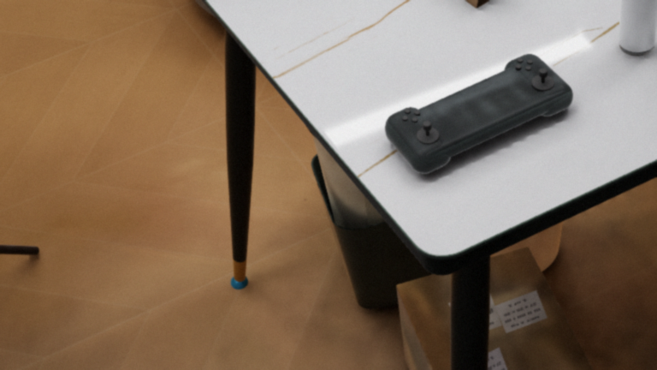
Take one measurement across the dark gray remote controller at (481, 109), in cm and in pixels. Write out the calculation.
Actual size ≈ 20.9 cm
Edge pixels: (397, 149), (557, 74)
Apparent size = √((557 − 397)² + (149 − 74)²) = 177 px
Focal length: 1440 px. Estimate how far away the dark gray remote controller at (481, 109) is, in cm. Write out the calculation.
Distance from the camera = focal length × actual size / apparent size = 1440 × 20.9 / 177 = 170.0 cm
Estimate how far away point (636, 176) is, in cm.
160.2
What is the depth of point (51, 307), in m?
2.540
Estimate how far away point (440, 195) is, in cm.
156.9
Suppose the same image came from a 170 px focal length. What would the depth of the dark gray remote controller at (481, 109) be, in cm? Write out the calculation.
Distance from the camera = focal length × actual size / apparent size = 170 × 20.9 / 177 = 20.1 cm
